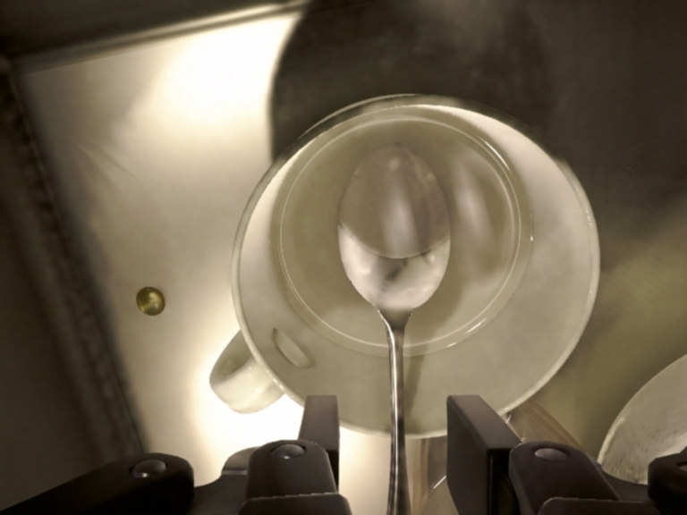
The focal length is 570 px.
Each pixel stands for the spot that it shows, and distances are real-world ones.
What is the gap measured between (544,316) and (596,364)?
0.10 m

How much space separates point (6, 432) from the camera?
207 mm

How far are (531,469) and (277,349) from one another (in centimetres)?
12.1

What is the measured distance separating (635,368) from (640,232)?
69mm

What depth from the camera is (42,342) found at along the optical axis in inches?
9.26

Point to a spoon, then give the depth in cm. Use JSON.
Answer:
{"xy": [391, 288], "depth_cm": 20.6}

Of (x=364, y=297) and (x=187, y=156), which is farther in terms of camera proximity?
(x=187, y=156)

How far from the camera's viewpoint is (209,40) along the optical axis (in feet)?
0.72

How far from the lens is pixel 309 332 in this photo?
0.22 m

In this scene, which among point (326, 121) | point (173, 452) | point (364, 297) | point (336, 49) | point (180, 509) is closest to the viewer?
point (180, 509)

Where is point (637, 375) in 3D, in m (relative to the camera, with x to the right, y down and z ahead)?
(0.141, 0.057, 0.272)

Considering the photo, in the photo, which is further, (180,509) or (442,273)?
(442,273)

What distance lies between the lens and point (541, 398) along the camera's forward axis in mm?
276

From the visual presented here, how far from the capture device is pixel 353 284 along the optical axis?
201 mm

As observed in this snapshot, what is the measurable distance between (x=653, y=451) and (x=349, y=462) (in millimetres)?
138

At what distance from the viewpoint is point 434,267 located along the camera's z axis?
8.19 inches

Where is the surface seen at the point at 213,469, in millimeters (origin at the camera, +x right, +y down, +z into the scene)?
(-64, 105, 280)

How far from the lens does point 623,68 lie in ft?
0.73
